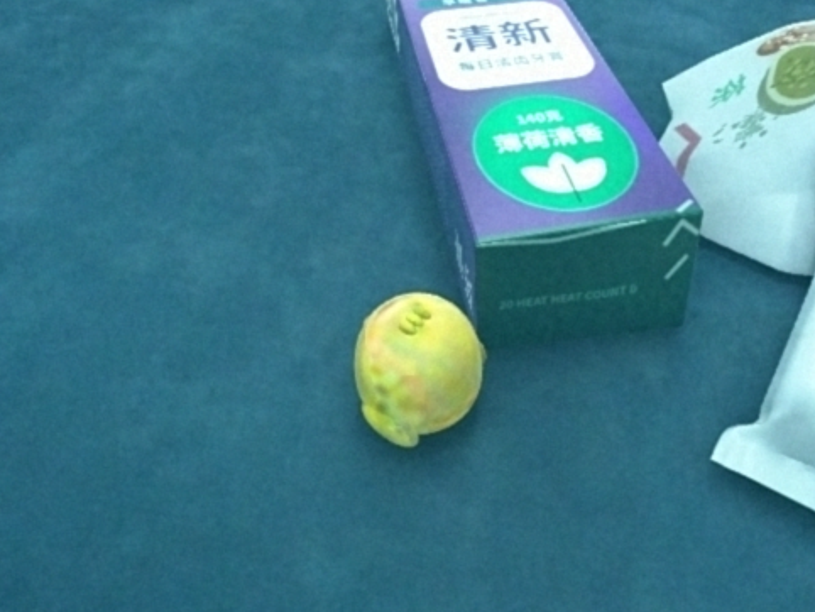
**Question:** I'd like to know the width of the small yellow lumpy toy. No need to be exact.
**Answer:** 3 cm wide.

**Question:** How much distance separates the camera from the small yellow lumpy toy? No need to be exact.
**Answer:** Looks like 13 cm.

